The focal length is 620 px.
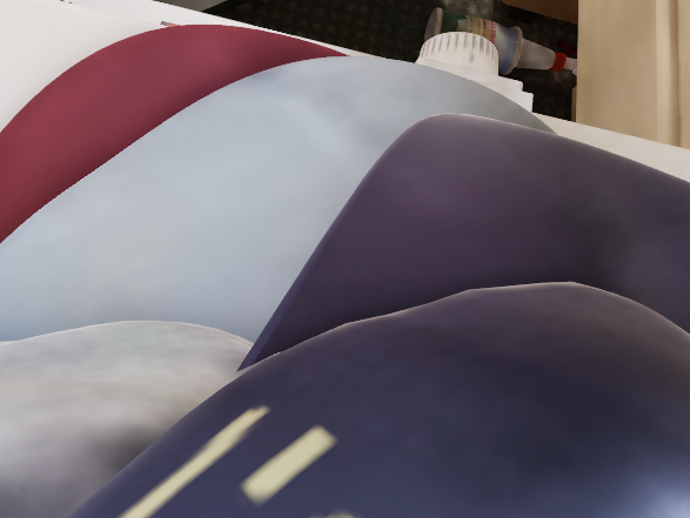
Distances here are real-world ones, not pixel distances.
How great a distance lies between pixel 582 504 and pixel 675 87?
1.459 feet

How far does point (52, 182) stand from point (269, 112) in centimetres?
7.1

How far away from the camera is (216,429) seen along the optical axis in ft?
0.22

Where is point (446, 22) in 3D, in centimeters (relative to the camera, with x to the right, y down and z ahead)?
(17.0, -39.8, 104.0)

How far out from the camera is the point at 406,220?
0.309 ft

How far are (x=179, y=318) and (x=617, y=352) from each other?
98mm

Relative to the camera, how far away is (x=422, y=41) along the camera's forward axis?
1115 mm

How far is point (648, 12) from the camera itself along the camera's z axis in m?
0.45

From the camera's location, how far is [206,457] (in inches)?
2.54

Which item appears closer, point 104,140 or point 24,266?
point 24,266

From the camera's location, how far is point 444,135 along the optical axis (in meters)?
0.12

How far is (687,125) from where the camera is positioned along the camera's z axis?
1.289 ft

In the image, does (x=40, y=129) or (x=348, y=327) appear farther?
(x=40, y=129)

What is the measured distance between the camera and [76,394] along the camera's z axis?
8.8cm

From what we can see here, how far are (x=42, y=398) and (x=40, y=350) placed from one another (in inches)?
0.87

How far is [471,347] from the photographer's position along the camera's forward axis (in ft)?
0.23

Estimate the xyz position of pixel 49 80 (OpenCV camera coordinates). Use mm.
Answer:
(-97, -59, 202)

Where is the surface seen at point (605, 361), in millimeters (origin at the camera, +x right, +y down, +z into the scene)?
(28, 11, 66)

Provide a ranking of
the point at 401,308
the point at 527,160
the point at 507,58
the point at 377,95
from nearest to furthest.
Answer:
the point at 401,308, the point at 527,160, the point at 377,95, the point at 507,58

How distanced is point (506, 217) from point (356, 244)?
0.03 metres

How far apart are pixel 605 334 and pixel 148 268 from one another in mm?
109

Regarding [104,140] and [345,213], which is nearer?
[345,213]

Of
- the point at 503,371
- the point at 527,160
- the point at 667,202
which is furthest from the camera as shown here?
the point at 667,202
